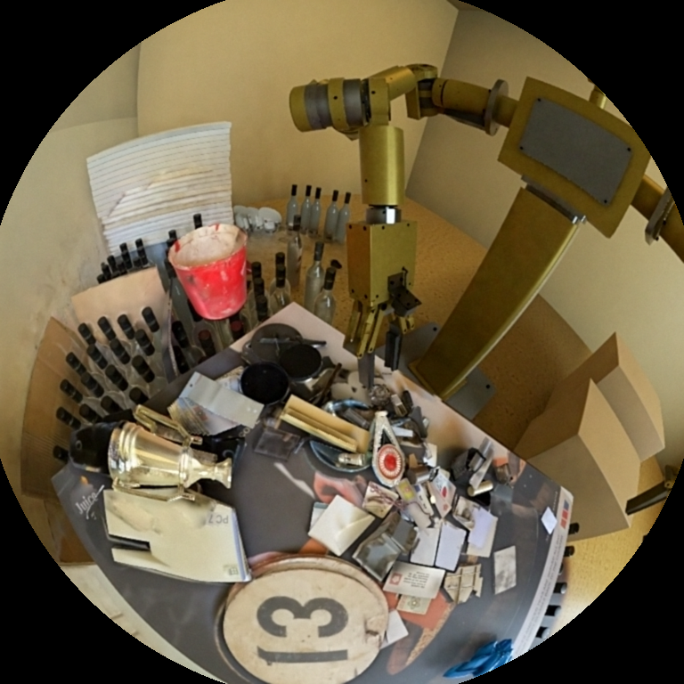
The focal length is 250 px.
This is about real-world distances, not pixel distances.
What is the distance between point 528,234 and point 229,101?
193.3 cm

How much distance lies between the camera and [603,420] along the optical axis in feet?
1.585

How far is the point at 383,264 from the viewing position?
266 mm

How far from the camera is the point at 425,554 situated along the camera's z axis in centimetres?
25.8

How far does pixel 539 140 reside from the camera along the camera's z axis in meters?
0.274

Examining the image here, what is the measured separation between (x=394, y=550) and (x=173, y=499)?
10.67 inches

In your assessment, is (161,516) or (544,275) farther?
(544,275)

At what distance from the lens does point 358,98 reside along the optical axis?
16.3 centimetres

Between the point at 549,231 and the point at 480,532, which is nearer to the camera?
the point at 480,532

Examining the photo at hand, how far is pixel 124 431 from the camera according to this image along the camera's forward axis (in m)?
0.179

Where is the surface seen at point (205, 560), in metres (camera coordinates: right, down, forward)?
(-0.158, 0.253, 0.177)

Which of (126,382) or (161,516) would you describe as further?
(126,382)

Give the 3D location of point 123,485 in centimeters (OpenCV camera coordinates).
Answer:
(-22.6, 14.9, 15.5)

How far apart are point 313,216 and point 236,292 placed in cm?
108.4

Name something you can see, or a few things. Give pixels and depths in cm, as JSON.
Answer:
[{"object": "red container", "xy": [218, 248], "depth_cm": 52.1}, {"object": "flat cream panel", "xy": [187, 533], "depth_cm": 18.5}, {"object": "grey box", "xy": [381, 541], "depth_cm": 24.6}]

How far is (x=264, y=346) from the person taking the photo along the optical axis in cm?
43.3

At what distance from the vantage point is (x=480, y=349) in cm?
63.9

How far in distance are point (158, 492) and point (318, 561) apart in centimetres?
21.5
